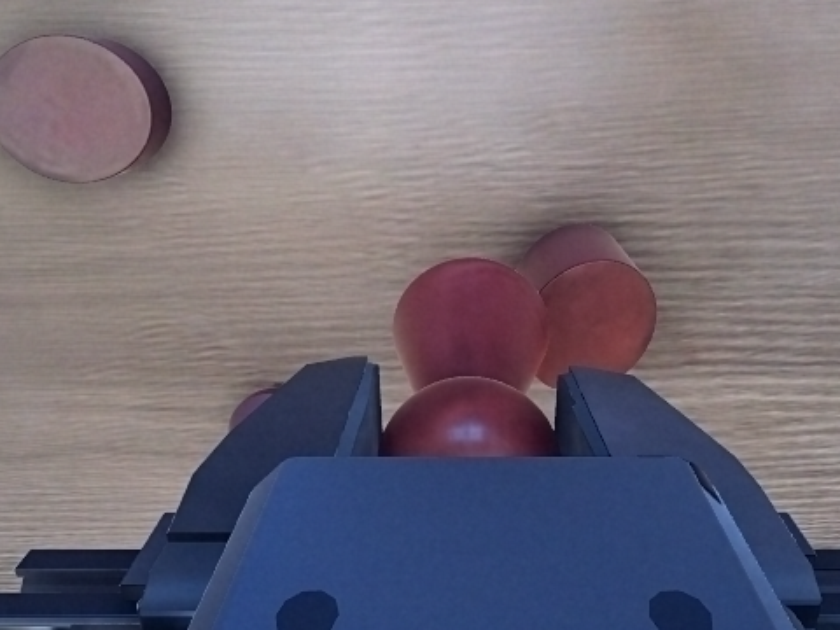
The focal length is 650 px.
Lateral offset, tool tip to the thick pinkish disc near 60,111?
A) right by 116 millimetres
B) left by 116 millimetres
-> B) left by 116 millimetres
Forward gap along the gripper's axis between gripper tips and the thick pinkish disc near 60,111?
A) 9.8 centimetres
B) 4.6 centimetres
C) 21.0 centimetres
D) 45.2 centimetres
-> A) 9.8 centimetres
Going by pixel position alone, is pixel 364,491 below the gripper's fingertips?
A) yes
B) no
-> A) yes
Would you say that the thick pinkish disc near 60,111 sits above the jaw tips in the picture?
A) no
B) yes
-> B) yes
